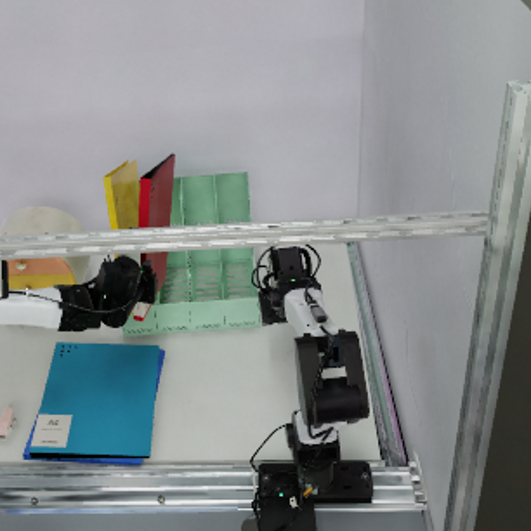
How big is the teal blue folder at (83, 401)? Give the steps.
True size ~ 23.7 cm
Opposite edges: (41, 399), (154, 406)
Size in the image = sqrt((154 - 41)**2 + (406 - 399)**2) = 113 px
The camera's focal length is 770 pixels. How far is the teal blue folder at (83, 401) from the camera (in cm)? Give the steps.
Distance = focal length * true size / size in the image = 770 * 23.7 / 113 = 161.5 cm
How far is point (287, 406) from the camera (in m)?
1.579
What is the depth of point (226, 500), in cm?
139.3
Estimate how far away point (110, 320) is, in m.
1.390
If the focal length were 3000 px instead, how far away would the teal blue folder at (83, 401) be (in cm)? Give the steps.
Distance = focal length * true size / size in the image = 3000 * 23.7 / 113 = 629.2 cm
